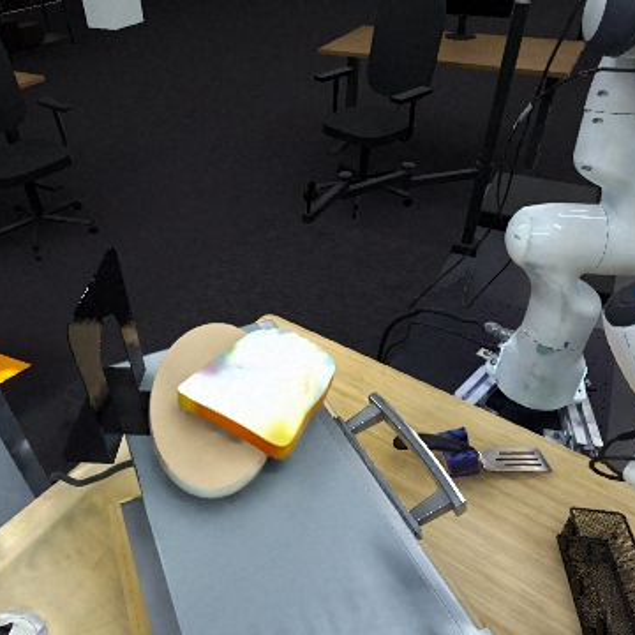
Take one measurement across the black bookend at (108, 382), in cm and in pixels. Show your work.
Actual size: about 19.3 cm
Endpoints: (105, 463), (114, 247)
Size in the image = sqrt((114 - 105)^2 + (463 - 247)^2) = 216 px
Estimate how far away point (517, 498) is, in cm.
70.9
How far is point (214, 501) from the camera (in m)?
0.444
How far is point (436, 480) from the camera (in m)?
0.448
